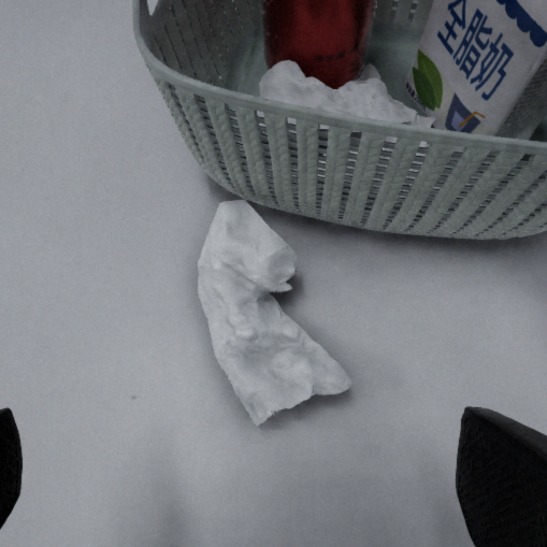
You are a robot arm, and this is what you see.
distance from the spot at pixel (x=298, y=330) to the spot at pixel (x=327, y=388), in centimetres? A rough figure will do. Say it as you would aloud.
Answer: three centimetres
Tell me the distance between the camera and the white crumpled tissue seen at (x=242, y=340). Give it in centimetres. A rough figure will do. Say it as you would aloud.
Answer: twenty-two centimetres
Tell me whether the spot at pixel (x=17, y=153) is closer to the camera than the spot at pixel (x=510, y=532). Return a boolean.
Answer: false
